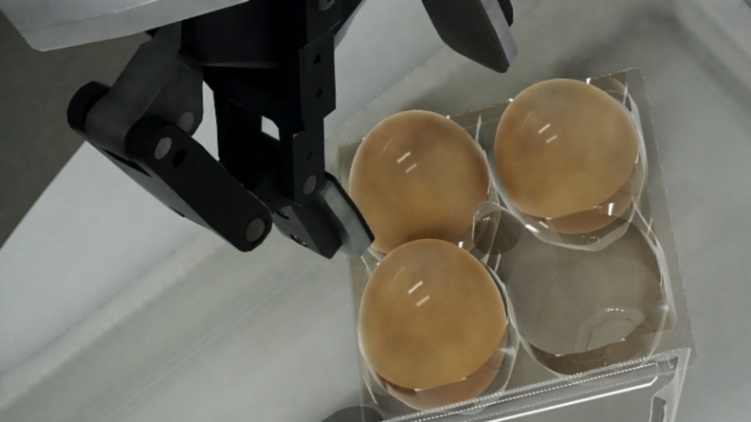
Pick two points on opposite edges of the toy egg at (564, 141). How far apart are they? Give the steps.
Real span ≈ 4.1 cm
Edge pixels: (549, 79), (581, 210)
Span in the image = sqrt((581 - 549)^2 + (210 - 79)^2) = 135 px
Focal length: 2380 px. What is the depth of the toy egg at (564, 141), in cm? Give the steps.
Distance from the camera = focal length * real span / span in the image = 2380 * 4.1 / 135 = 72.3 cm
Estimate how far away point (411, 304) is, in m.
0.70
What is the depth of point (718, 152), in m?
0.77
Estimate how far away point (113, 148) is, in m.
0.52
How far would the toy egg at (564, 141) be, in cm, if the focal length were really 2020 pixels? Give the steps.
Distance from the camera = focal length * real span / span in the image = 2020 * 4.1 / 135 = 61.3 cm
